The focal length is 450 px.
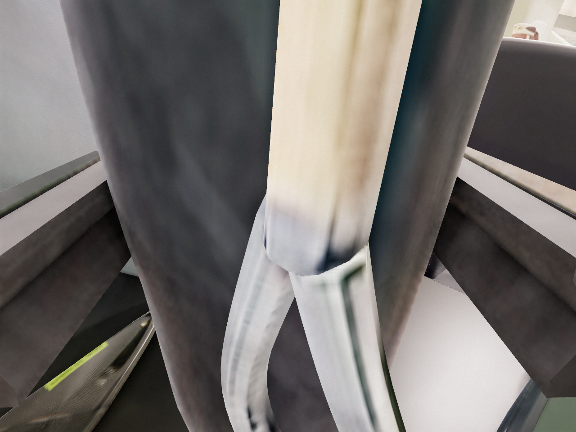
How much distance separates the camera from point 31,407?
10.37 inches

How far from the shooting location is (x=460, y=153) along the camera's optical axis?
71mm

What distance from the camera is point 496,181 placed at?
3.20 inches

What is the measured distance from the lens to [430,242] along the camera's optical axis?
0.08 meters

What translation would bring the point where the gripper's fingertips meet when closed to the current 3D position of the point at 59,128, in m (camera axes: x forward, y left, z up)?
(0.153, 0.137, 0.043)

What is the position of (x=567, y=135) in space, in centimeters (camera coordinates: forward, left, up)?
(68.4, -42.3, 12.2)

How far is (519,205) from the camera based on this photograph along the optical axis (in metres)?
0.07

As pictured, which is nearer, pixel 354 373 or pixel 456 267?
pixel 354 373

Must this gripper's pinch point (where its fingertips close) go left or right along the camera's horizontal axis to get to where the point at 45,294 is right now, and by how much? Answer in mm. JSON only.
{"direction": "left", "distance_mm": 35}

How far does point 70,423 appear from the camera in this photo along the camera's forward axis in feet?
0.85

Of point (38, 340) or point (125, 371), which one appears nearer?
point (38, 340)

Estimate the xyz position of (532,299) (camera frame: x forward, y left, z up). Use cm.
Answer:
(6.5, -3.5, -1.2)

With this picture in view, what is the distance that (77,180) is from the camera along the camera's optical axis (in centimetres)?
8.5

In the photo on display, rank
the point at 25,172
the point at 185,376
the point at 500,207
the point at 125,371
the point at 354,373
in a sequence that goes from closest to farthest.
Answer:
1. the point at 354,373
2. the point at 500,207
3. the point at 185,376
4. the point at 125,371
5. the point at 25,172

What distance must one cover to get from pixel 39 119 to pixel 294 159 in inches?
11.26

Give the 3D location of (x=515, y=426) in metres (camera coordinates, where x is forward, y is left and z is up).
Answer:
(0.218, -0.110, -0.102)

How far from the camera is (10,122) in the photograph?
283mm

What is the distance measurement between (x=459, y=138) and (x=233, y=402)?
0.06 metres

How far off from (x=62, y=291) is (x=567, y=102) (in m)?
0.78

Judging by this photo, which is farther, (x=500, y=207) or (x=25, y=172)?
(x=25, y=172)

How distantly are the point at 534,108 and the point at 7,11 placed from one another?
0.71m

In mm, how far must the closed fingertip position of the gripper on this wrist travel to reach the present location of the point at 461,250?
50

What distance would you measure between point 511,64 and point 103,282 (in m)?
0.77

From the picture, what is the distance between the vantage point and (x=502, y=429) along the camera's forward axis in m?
0.23

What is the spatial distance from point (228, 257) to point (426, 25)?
0.04m

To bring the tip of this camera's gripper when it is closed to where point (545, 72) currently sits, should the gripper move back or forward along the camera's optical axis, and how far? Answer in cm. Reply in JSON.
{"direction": "forward", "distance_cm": 56.7}

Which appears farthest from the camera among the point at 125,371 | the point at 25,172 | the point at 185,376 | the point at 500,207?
the point at 25,172
